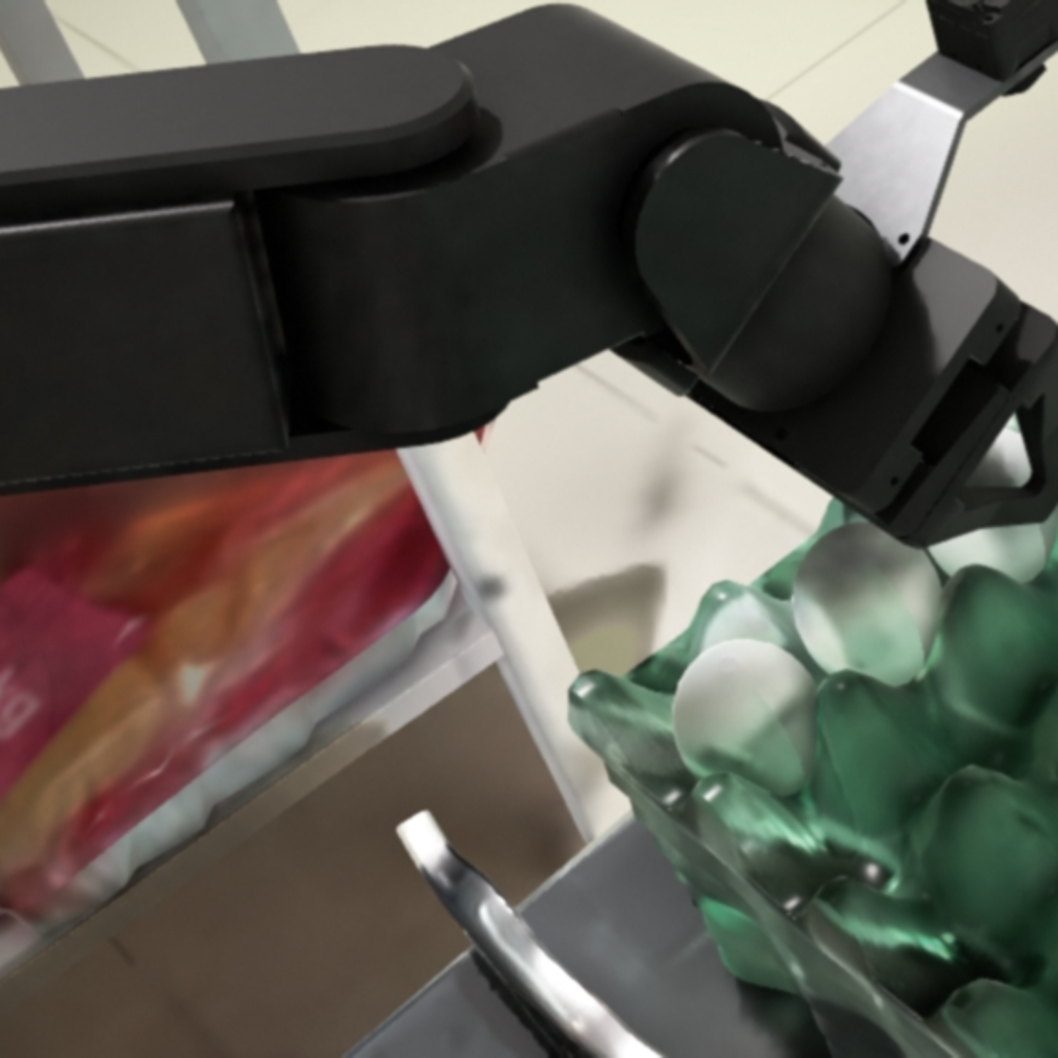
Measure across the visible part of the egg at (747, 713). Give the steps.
Physical span ≈ 3.9 cm
Opposite edges: (674, 702), (817, 725)
Span in pixels = √((817 − 674)² + (725 − 702)²) = 145 px
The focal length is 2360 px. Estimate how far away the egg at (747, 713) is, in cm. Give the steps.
Distance = focal length × physical span / span in pixels = 2360 × 3.9 / 145 = 63.5 cm
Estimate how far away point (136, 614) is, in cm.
151.6
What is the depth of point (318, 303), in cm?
49.7
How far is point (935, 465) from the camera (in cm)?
58.8
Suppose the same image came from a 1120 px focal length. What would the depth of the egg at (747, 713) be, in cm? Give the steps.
Distance = focal length × physical span / span in pixels = 1120 × 3.9 / 145 = 30.1 cm
